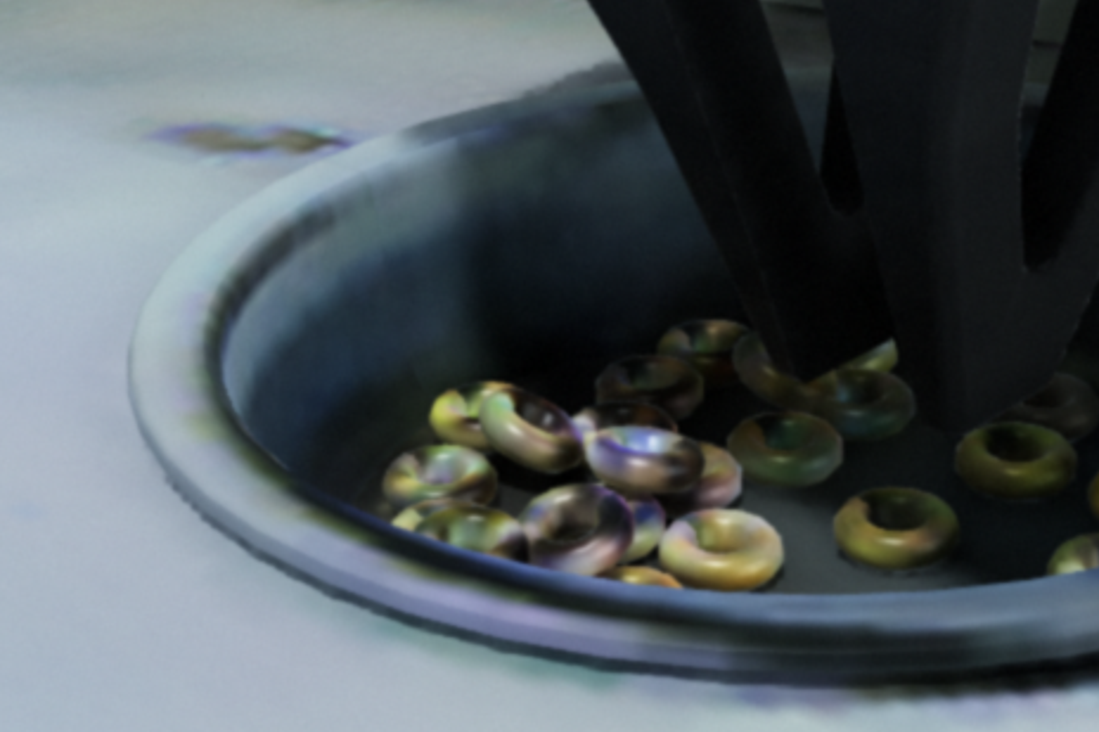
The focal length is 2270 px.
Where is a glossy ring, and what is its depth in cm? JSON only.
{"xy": [988, 460], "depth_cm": 21.5}
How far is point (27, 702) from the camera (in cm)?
16.0
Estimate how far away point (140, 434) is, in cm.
19.1
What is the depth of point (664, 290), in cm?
25.3
